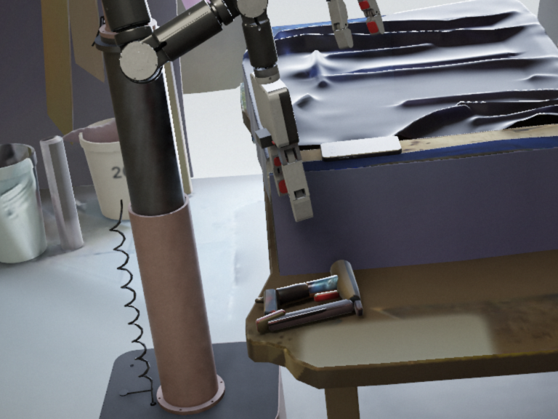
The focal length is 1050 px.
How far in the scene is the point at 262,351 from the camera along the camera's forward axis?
2.06 m

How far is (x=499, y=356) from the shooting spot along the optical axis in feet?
6.39

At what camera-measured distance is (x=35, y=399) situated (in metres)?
3.43

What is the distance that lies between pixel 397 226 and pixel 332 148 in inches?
8.53

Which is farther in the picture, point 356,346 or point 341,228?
point 341,228

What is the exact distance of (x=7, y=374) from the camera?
11.746 ft

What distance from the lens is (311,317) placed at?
82.22 inches

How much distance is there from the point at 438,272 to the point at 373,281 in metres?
0.14

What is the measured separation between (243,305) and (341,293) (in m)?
1.72

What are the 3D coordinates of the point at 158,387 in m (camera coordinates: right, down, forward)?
(-0.340, 0.503, 2.984)

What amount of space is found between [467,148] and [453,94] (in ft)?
1.14

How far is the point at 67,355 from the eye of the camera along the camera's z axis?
365.0 centimetres

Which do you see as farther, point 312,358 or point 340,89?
point 340,89

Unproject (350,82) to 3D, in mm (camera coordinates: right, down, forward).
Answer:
(180, -319, 2650)

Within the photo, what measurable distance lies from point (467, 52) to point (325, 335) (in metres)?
1.06

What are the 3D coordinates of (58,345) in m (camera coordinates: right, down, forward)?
(-0.776, 0.479, 3.710)

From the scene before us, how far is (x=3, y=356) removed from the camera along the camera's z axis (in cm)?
368.5

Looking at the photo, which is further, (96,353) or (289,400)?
(96,353)

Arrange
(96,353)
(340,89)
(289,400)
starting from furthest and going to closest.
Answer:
1. (96,353)
2. (289,400)
3. (340,89)

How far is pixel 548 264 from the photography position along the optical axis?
2.21 m

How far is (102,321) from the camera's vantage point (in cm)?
382.8

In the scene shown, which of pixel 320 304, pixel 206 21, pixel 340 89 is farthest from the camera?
pixel 340 89

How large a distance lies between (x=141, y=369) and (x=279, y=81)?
4.540 ft
